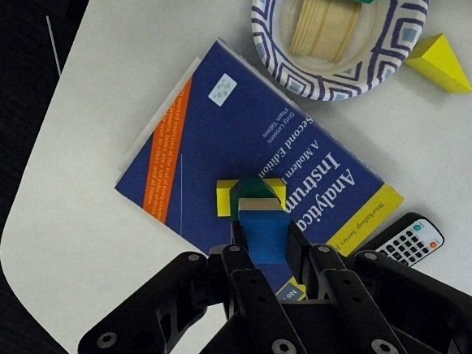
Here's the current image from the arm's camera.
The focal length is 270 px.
Along the tool axis, the green octagonal block at (246, 184) sits beyond the tool tip by 1.9 inches.
The lateral move that lines the hand up with the wooden block at (335, 28) is 3.4 inches right.
The camera is separated from the yellow wedge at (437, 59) by 9.6 inches.
The left-right offset of the yellow wedge with respect to the end effector is 6.9 inches right.
